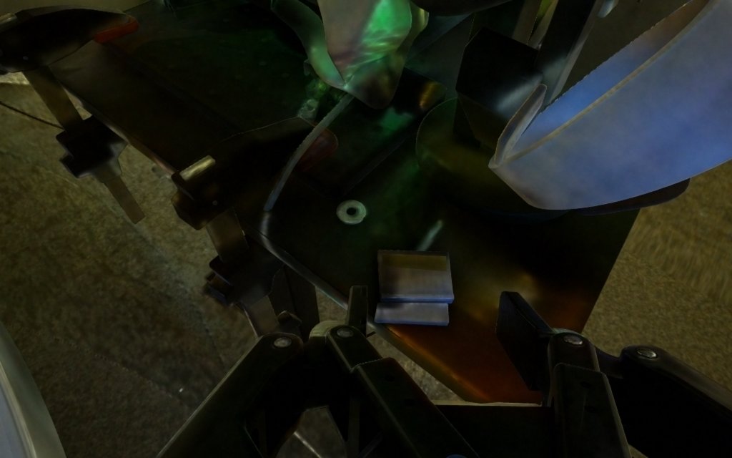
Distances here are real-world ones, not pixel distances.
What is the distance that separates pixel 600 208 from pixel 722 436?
0.296 ft

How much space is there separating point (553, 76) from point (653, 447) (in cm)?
13.1

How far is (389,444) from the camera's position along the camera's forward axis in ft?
0.261

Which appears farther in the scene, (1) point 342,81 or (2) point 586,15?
(1) point 342,81

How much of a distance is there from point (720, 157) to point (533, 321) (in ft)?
0.231

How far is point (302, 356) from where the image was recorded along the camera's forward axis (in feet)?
0.368

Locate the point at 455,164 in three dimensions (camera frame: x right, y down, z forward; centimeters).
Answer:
(6.0, -4.3, 25.9)

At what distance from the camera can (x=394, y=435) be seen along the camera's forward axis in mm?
76

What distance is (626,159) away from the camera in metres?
0.115

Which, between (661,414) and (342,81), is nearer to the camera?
(661,414)

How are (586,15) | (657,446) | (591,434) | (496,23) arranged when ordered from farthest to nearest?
(496,23)
(586,15)
(657,446)
(591,434)

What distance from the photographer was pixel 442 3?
0.162 m

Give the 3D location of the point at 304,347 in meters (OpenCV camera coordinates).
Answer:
(-0.019, 0.036, 0.118)

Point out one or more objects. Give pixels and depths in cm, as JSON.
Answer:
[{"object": "washer", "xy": [357, 216], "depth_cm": 24.4}, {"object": "cord", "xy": [279, 184], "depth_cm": 24.1}, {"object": "metal bracket", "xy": [414, 296], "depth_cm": 20.7}, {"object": "white curved band", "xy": [617, 162], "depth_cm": 11.7}]

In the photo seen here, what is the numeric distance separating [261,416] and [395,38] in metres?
0.191

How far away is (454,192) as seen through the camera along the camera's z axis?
0.246m

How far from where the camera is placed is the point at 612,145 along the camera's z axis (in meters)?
0.115

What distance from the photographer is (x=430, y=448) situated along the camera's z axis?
7.1 cm
